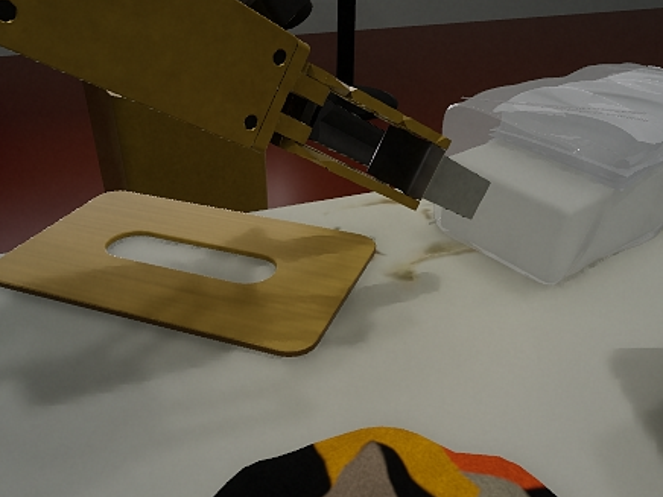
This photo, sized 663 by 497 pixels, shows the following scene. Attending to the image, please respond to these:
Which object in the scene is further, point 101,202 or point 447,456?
point 101,202

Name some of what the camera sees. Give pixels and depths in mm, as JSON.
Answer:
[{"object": "tissue box lid", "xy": [288, 326], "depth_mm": 338}]

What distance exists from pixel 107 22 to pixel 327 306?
0.205 meters

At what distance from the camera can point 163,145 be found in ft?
2.223

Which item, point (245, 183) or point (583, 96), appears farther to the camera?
point (245, 183)

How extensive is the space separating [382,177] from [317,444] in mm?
117

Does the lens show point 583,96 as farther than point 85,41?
Yes

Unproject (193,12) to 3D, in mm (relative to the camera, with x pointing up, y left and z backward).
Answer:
(68, 40, -194)

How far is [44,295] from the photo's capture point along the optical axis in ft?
1.197

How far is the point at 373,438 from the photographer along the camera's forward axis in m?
0.270

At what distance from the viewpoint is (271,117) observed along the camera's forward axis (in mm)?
225

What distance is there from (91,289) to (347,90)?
0.674 ft

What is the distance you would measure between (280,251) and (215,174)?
34.2 cm

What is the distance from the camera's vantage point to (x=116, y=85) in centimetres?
18.9

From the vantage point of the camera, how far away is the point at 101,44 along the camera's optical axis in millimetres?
182

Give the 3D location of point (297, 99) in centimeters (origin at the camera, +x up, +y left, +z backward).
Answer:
(5.8, 1.3, -25.8)

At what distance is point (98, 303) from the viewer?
0.355 meters

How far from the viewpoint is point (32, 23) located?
6.70 inches
